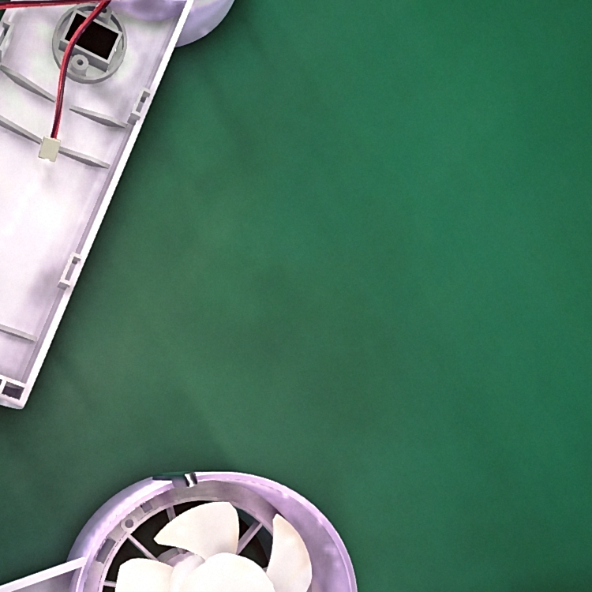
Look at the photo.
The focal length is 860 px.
the depth at point (x=141, y=423)? Use cm.

23.8

I'm trying to tell which is farther from the camera, point (x=195, y=303) or point (x=579, y=21).

point (x=579, y=21)

Tell me the distance between point (x=195, y=303) and point (x=242, y=522). Use cm.

6.4

Calculate the distance from point (x=2, y=123) to point (x=141, y=423). Use cm.

8.7

Looking from the camera, how much further away is point (x=191, y=118) than point (x=171, y=511)? Use cm.

4.5

